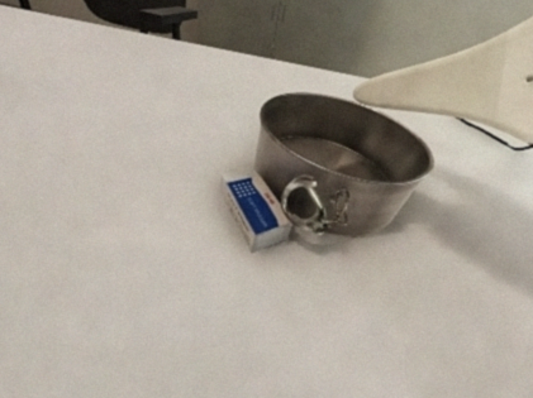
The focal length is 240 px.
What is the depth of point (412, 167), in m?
0.12
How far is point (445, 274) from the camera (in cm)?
9.8
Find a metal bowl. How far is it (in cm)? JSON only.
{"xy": [301, 137], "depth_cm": 15.8}
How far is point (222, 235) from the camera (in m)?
0.09
